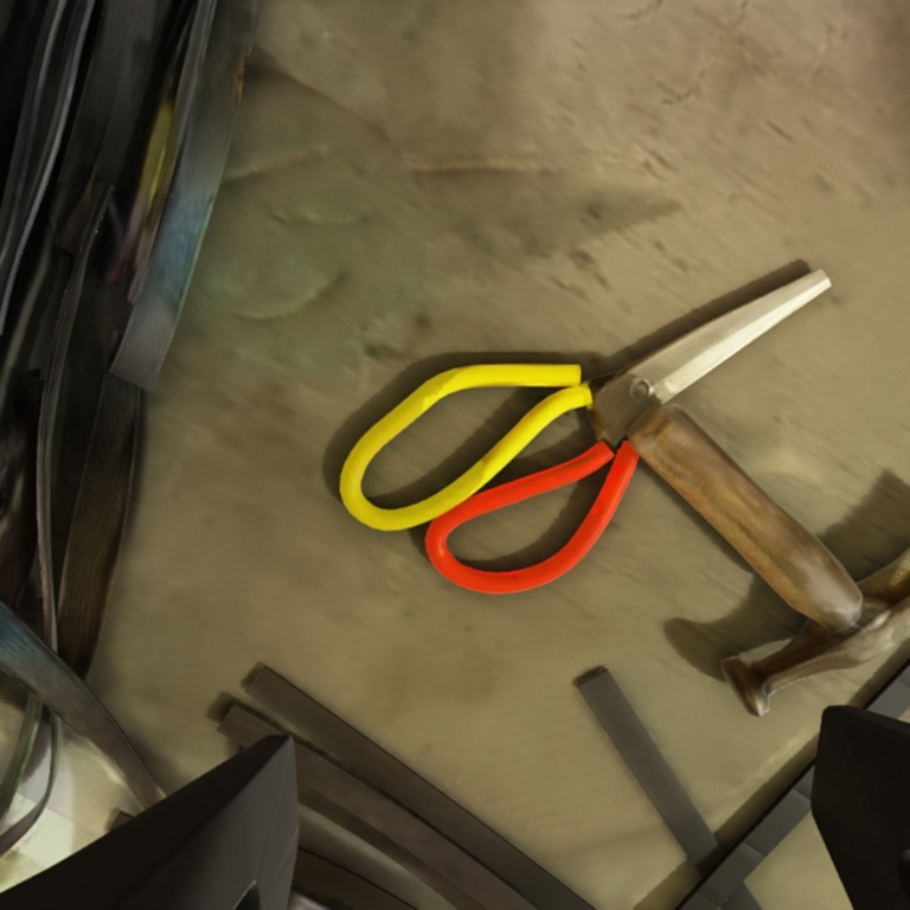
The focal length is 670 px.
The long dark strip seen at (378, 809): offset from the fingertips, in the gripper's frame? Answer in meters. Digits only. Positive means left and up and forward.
[+0.049, -0.190, +0.213]
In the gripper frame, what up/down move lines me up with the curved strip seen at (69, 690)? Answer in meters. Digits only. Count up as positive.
-0.113
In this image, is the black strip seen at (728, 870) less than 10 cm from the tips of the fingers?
Nope
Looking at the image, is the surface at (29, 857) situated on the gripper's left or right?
left
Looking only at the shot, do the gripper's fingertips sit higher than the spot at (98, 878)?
Yep
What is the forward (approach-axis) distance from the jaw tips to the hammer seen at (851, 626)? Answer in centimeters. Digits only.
19.5
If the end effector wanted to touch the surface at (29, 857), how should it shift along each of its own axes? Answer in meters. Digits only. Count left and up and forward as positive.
[+0.237, -0.234, +0.229]
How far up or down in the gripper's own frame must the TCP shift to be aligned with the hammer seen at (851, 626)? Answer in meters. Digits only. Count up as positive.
-0.083
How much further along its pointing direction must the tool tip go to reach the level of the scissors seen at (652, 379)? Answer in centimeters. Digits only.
21.2
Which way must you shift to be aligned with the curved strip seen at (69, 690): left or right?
left
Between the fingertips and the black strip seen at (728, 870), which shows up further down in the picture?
The black strip seen at (728, 870)
